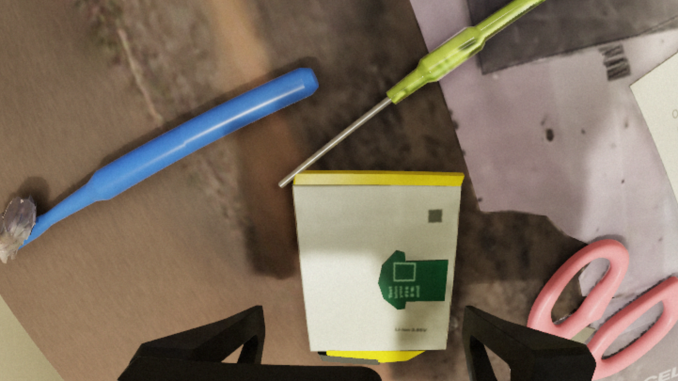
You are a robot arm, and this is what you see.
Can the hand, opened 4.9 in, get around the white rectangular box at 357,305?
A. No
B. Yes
B
